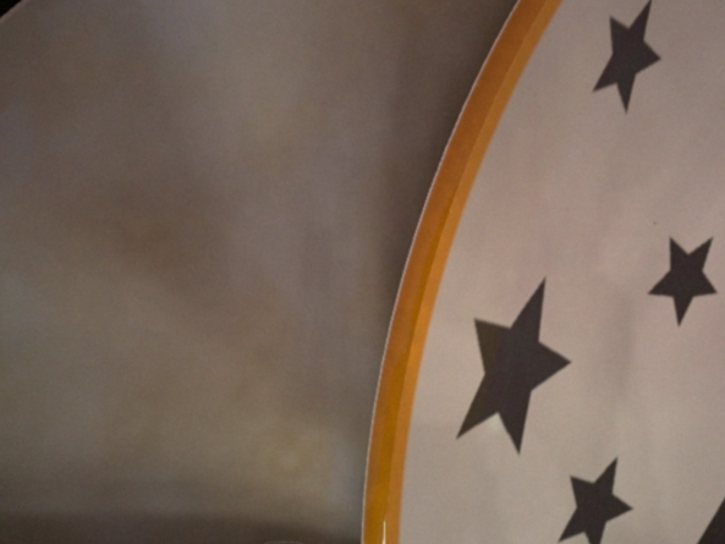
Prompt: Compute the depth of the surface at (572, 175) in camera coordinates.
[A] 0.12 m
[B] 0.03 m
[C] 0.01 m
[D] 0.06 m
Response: A

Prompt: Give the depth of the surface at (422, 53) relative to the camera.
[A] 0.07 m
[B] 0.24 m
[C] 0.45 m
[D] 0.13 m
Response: D

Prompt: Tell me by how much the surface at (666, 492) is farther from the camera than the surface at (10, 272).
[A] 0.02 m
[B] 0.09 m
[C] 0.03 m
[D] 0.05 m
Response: C

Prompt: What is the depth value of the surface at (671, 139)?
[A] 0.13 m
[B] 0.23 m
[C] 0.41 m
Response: A

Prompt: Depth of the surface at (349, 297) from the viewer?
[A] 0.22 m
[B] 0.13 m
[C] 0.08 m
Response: B

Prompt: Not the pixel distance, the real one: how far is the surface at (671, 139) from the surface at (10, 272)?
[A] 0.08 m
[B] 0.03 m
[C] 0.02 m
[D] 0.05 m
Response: A

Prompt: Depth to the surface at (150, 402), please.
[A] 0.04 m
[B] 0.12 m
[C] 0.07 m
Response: B

